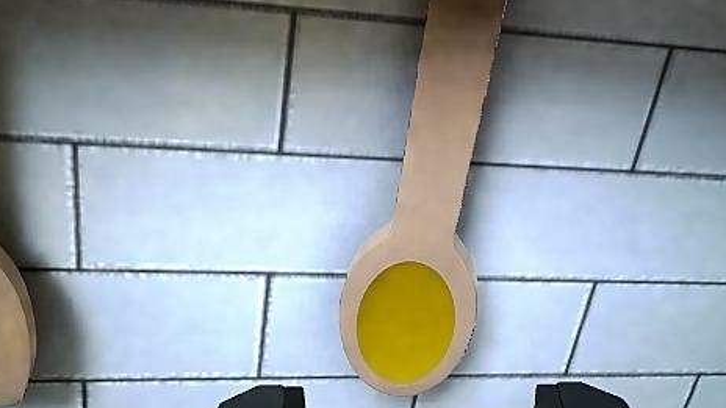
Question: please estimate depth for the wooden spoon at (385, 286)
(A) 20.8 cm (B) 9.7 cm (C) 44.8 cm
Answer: A

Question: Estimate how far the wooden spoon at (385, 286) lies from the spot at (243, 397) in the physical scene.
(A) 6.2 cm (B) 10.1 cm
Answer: B

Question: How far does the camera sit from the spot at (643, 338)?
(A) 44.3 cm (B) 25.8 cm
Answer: B

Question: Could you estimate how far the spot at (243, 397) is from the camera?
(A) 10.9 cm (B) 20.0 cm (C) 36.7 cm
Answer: A

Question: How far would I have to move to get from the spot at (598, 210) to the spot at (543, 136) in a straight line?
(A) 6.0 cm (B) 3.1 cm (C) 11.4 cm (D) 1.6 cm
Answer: B

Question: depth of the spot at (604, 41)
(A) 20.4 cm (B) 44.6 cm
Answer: A

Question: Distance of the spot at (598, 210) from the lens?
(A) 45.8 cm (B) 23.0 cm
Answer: B

